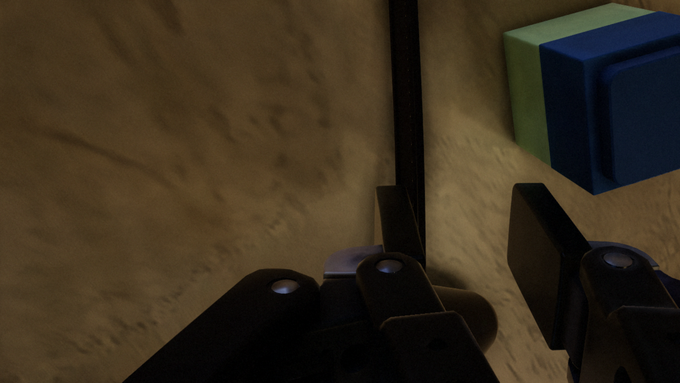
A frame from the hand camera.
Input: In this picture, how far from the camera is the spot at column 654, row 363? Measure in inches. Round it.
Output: 4 inches, roughly.
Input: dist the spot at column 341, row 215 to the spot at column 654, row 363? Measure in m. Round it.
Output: 0.11 metres or so.
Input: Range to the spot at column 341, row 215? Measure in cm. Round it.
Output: The spot at column 341, row 215 sits about 19 centimetres away.
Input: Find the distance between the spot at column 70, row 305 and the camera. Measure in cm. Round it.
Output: About 18 centimetres.
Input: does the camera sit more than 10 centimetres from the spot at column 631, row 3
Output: Yes
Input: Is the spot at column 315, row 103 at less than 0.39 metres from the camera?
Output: Yes
